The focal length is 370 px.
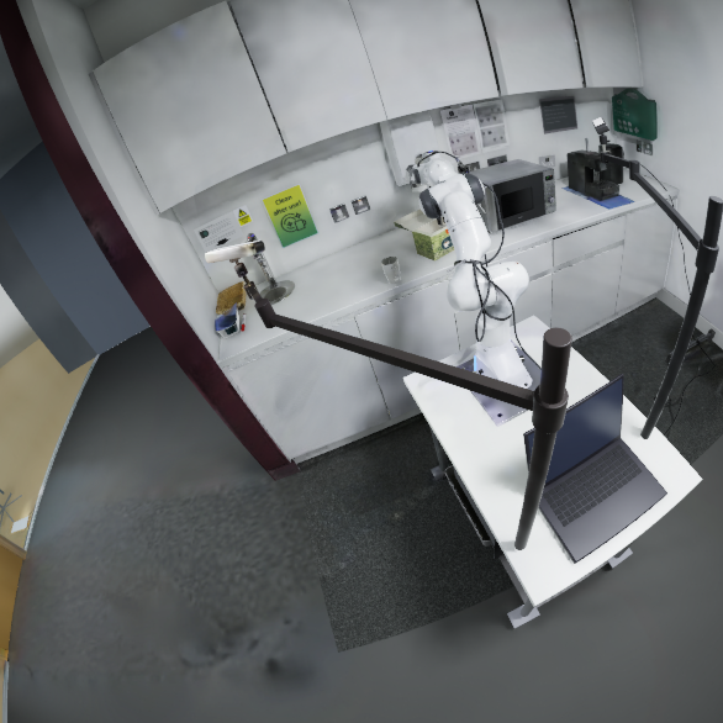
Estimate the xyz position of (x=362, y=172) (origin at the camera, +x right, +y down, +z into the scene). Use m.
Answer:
(0.005, -0.971, 1.735)

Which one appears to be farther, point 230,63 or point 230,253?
point 230,63

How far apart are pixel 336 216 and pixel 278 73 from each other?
32.67 inches

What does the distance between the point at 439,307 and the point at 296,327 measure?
1.076 meters

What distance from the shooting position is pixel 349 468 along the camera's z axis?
6.617 ft

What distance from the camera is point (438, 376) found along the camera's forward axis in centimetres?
53.8

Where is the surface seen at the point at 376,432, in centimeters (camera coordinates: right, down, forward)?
(9.1, 41.6, 214.9)

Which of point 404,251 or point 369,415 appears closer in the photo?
point 404,251

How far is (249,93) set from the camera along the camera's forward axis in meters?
1.128

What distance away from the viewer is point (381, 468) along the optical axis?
77.14 inches

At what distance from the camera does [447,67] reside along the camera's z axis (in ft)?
4.081

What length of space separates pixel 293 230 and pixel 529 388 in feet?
4.534

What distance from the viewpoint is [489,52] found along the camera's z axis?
1.219 m

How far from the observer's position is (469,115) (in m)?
1.654

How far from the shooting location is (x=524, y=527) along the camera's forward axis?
68.5cm

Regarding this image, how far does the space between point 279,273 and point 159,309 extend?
2.612 ft

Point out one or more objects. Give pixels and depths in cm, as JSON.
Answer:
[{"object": "laptop", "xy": [608, 480], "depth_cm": 80.9}, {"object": "drawer", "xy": [578, 246], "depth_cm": 165.9}, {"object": "wall cupboard door", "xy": [423, 19], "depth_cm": 108.4}]

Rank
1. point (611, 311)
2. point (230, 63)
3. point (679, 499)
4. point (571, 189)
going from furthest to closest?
1. point (611, 311)
2. point (571, 189)
3. point (230, 63)
4. point (679, 499)
